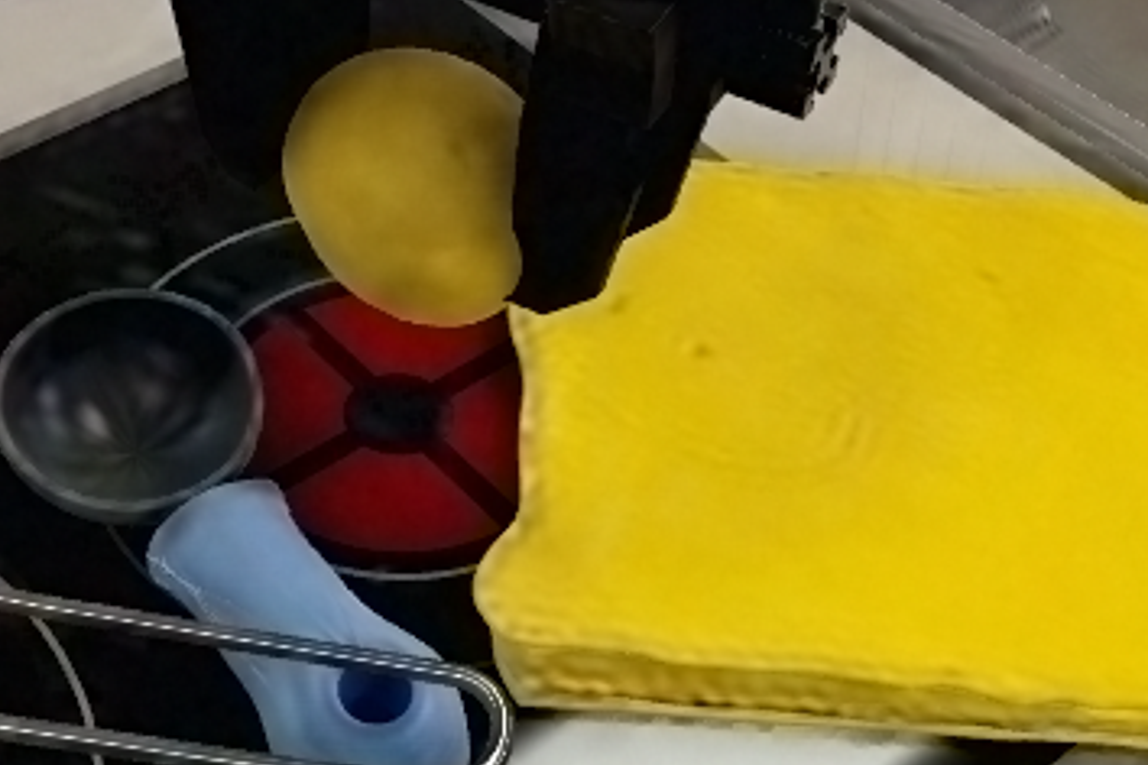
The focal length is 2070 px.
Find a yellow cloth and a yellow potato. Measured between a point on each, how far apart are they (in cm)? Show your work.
Yellow cloth: pixel (809, 546), depth ≈ 27.5 cm
Yellow potato: pixel (442, 157), depth ≈ 25.2 cm
Difference in the image plane ≈ 7.0 cm
Depth difference = 27.5 − 25.2 = 2.3 cm
Total distance = √(difference in the image plane² + depth difference²) = √(7.0² + 2.3²) = 7.4 cm
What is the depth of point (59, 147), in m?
0.34
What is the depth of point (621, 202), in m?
0.24
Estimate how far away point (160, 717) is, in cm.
26.0
